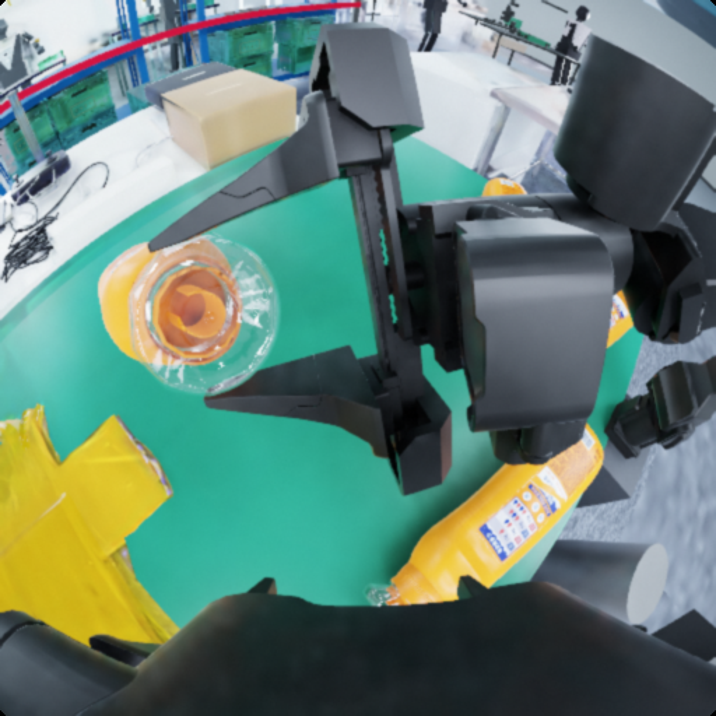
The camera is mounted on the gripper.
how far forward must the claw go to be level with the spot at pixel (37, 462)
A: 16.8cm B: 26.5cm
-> A
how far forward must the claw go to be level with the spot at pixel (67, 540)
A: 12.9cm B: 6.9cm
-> A
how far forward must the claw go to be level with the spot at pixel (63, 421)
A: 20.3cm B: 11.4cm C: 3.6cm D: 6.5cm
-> A
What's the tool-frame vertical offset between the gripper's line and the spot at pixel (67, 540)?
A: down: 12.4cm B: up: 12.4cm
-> A
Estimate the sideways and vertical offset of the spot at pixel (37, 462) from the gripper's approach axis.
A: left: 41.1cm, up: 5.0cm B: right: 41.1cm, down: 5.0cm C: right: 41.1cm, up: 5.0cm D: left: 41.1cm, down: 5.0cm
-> D
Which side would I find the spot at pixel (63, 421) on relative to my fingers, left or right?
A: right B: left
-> B
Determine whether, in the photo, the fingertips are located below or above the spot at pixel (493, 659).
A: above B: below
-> A
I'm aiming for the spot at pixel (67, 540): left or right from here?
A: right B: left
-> B
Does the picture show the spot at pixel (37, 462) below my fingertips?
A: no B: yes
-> A
